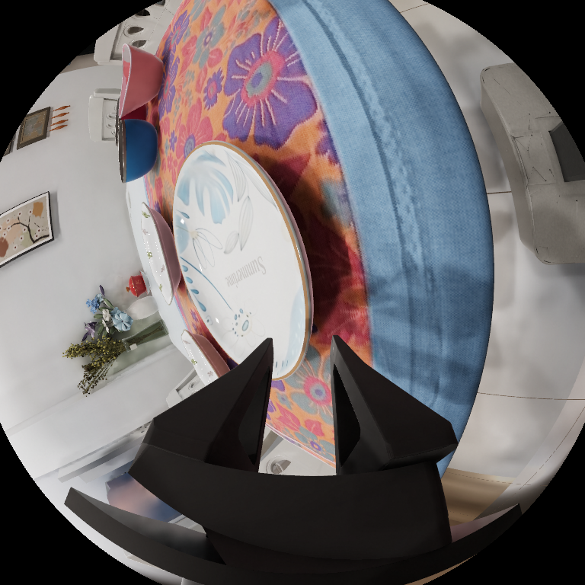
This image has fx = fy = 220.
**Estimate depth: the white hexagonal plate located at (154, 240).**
Approximately 40cm

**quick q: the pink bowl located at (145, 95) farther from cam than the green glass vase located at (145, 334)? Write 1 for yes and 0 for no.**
0

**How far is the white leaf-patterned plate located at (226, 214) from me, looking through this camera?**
Approximately 18cm

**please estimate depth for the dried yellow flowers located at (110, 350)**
Approximately 71cm

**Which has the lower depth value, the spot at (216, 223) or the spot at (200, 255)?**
The spot at (216, 223)

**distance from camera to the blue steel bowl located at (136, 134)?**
Approximately 22cm

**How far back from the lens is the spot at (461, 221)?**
Approximately 7cm

